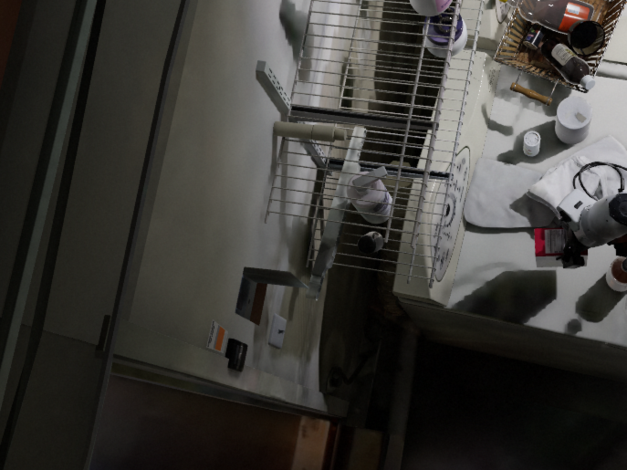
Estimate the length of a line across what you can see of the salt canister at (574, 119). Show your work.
Physical size: about 8.2 cm
Edge pixels: (555, 118), (590, 121)
Apparent size = sqrt((590 - 555)^2 + (121 - 118)^2) = 35 px
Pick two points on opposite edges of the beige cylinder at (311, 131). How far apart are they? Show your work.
Physical size: about 15.1 cm
Edge pixels: (273, 128), (346, 135)
Apparent size = sqrt((346 - 273)^2 + (135 - 128)^2) = 73 px
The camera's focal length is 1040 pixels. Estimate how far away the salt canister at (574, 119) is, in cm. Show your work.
Depth = focal length * physical size / apparent size = 1040 * 8.2 / 35 = 243.7 cm
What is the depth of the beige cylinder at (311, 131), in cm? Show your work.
Depth = focal length * physical size / apparent size = 1040 * 15.1 / 73 = 215.1 cm
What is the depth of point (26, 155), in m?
1.166
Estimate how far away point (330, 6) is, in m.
2.414
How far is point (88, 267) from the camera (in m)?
1.362
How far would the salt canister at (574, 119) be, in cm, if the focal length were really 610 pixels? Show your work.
Depth = focal length * physical size / apparent size = 610 * 8.2 / 35 = 142.9 cm
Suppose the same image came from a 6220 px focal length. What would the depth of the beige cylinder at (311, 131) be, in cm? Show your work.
Depth = focal length * physical size / apparent size = 6220 * 15.1 / 73 = 1286.6 cm
